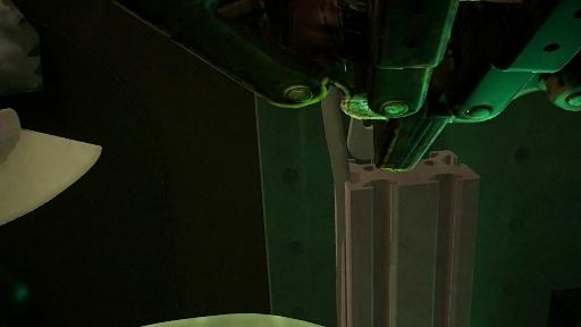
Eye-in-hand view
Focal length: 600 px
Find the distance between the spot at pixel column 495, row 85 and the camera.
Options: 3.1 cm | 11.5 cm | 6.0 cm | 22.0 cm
11.5 cm
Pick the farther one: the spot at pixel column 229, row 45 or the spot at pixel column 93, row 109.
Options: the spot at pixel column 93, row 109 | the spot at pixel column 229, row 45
the spot at pixel column 93, row 109
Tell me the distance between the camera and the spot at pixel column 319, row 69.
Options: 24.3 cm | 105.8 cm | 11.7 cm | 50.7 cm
11.7 cm
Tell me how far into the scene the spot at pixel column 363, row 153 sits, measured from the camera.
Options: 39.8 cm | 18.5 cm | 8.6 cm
18.5 cm
